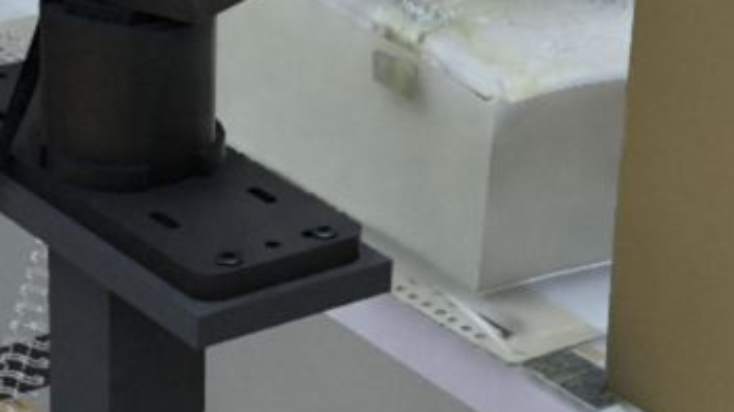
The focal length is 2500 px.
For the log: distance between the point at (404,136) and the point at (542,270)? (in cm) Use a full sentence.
A string stretched from the point at (404,136) to the point at (542,270) would measure 8.1 centimeters.
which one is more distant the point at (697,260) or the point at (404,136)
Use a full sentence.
Of the point at (697,260) and the point at (404,136), the more distant from the viewpoint is the point at (404,136).
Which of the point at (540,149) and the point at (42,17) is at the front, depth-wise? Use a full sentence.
Comparing the point at (540,149) and the point at (42,17), the smaller distance from the camera belongs to the point at (42,17).
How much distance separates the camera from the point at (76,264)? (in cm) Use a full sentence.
The camera is separated from the point at (76,264) by 86.8 centimeters.
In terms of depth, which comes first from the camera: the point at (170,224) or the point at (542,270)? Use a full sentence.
Of the point at (170,224) and the point at (542,270), the camera is closer to the point at (170,224).
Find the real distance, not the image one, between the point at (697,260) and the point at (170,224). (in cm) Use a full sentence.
The vector from the point at (697,260) to the point at (170,224) has a length of 19.8 centimeters.
